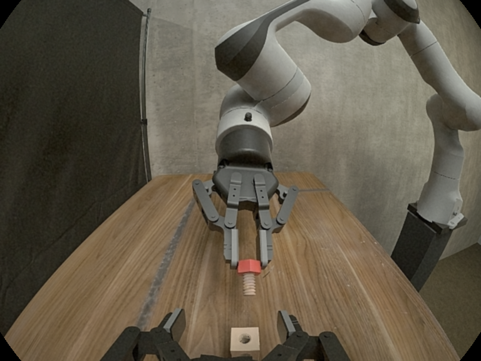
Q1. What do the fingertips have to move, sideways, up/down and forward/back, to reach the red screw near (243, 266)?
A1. Right by 0.012 m, up by 0.047 m, forward by 0.016 m

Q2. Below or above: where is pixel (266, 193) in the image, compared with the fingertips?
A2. Above

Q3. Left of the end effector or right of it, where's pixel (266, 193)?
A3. Right

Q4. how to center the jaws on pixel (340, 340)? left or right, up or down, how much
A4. Right by 0.145 m, down by 0.090 m

